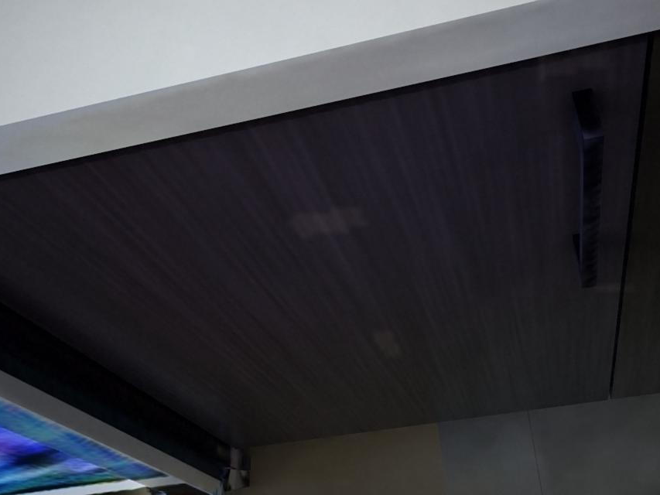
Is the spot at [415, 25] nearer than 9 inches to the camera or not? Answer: No
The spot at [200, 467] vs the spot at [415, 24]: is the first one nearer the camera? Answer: No
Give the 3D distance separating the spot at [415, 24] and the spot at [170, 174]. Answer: Taking depth into account, the spot at [415, 24] and the spot at [170, 174] are 8.0 inches apart.
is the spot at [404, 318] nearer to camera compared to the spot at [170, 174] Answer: No
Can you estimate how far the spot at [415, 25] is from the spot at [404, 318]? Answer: The direct distance between the spot at [404, 318] and the spot at [415, 25] works out to 16.0 inches.
